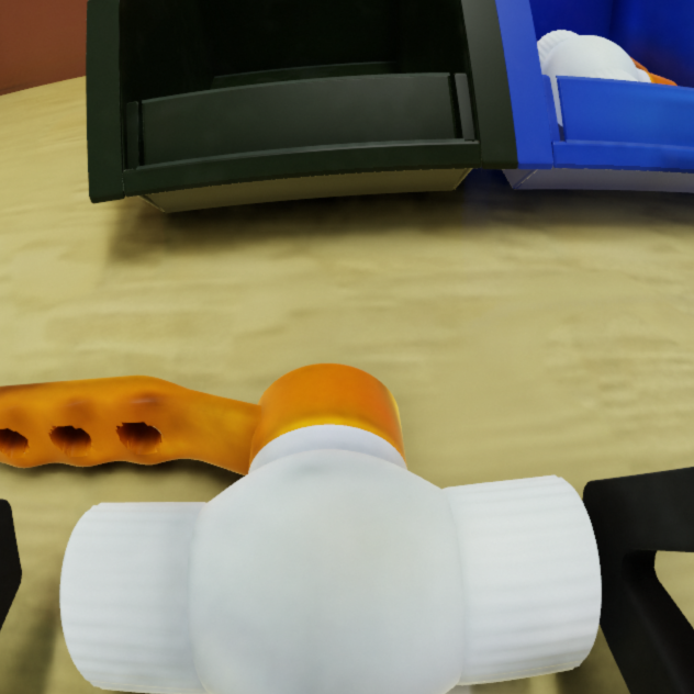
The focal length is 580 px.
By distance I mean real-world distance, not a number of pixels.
Now find how far the spot at <143, 552> is from the spot at <623, 615>.
approximately 6.5 cm
Find which of the spot at <143, 552> and the spot at <495, 133> lies farther from the camera.
the spot at <495, 133>
Next, the distance between the spot at <538, 552> and the spot at <495, 133>.
approximately 12.2 cm
